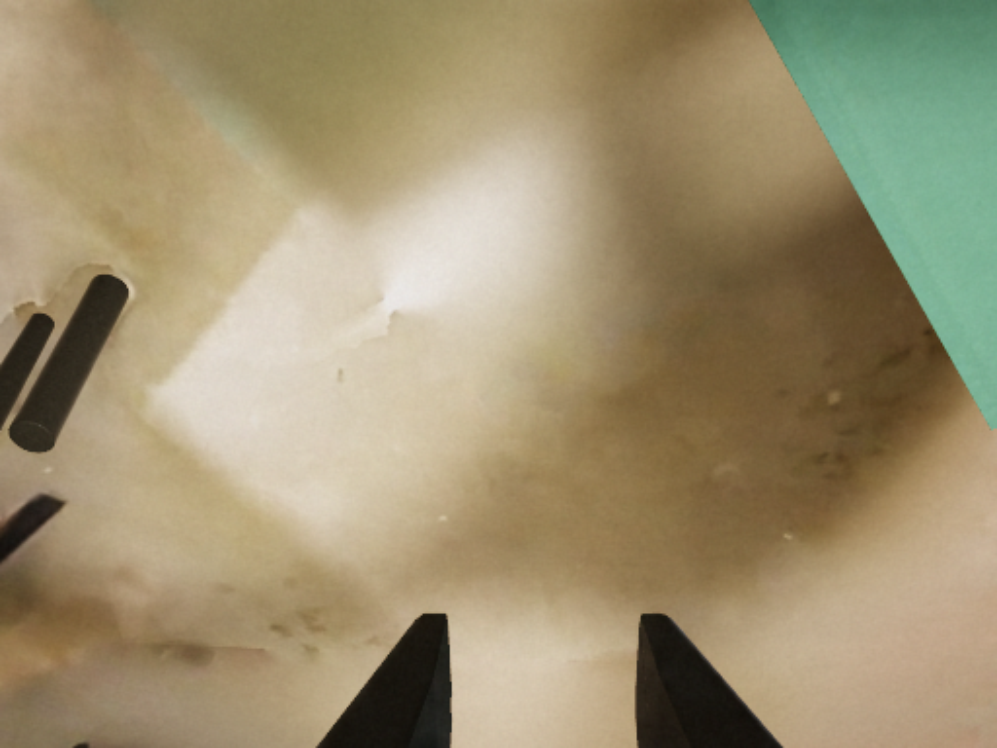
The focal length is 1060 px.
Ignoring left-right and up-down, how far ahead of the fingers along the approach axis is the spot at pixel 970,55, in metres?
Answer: approx. 0.187 metres
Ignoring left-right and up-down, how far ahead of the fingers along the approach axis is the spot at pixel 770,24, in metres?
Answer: approx. 0.185 metres
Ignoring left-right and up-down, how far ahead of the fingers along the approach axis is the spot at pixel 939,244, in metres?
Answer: approx. 0.199 metres
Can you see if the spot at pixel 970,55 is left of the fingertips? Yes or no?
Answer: no
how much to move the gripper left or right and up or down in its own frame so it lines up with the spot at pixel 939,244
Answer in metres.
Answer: 0.117 metres to the right, 0.027 metres down
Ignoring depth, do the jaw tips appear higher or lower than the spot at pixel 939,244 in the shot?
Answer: lower
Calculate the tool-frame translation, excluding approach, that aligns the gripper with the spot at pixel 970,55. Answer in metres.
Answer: 0.110 metres to the right, 0.029 metres up
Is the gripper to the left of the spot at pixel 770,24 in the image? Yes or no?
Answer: yes
